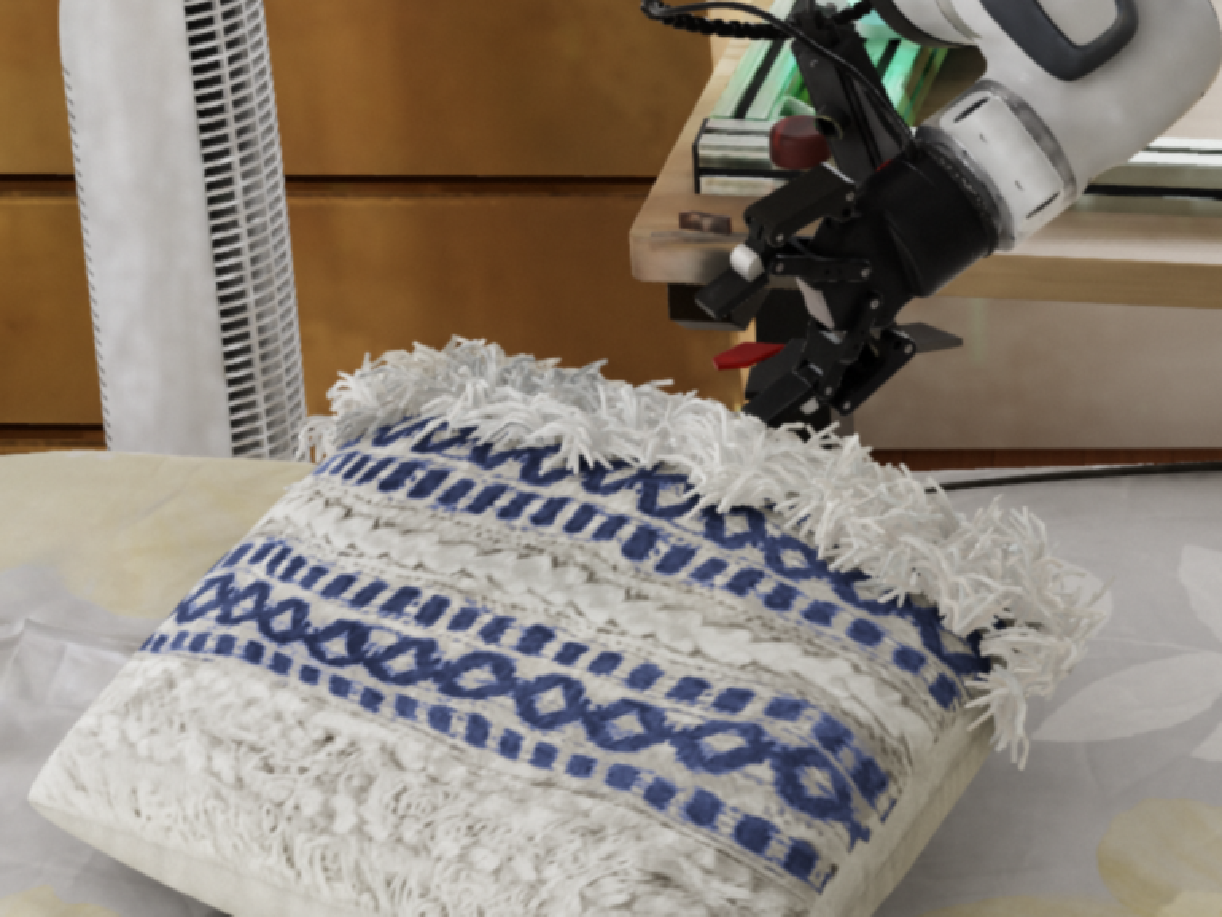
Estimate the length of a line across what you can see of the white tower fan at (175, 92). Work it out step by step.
Physical size ≈ 13.6 cm
Endpoints: (67, 105), (271, 82)
Size in pixels = √((271 − 67)² + (105 − 82)²) = 205 px
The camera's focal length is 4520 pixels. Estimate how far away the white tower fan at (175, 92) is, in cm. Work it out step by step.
Distance from the camera = focal length × physical size / size in pixels = 4520 × 13.6 / 205 = 299.9 cm
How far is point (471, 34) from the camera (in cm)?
341.9
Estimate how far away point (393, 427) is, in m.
2.444
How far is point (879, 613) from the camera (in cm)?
225.1
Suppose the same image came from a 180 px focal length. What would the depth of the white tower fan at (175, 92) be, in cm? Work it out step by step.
Distance from the camera = focal length × physical size / size in pixels = 180 × 13.6 / 205 = 11.9 cm
